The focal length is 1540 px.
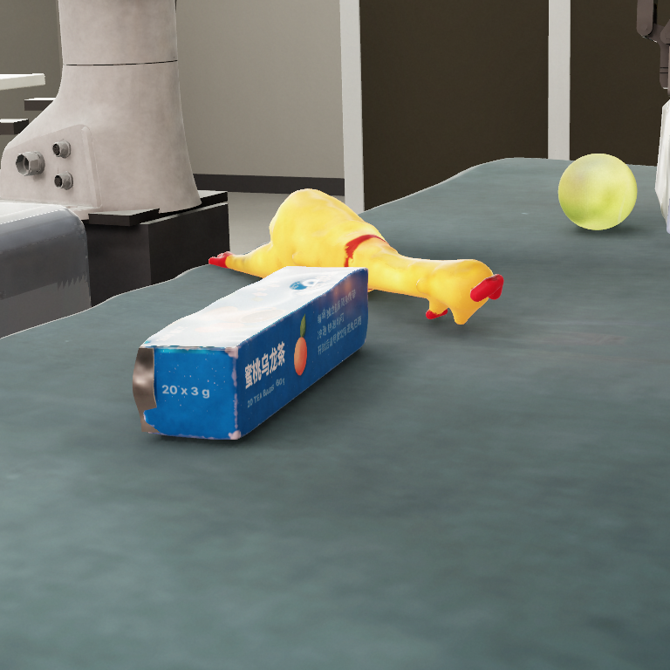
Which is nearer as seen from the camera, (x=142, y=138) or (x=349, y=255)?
(x=349, y=255)

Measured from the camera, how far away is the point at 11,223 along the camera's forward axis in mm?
1267

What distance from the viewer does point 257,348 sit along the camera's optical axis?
0.749 meters

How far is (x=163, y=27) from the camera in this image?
145.0 centimetres

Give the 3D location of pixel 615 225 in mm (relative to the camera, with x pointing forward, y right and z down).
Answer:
(1315, 240, -94)

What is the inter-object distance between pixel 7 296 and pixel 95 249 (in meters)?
0.225

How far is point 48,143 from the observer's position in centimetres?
147.2

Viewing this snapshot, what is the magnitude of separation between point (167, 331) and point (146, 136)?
722 mm

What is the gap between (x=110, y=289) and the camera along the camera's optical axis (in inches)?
57.57

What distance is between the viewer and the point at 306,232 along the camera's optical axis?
1067 millimetres

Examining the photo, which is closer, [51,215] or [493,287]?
[493,287]

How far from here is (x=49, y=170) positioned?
1.478 metres

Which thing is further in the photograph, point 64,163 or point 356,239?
point 64,163

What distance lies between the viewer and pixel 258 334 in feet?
2.460

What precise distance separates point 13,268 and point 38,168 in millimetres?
250

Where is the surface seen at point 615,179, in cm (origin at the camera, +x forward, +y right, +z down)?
(128.7, 23.5, -13.0)

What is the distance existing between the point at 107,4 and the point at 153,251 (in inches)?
9.09
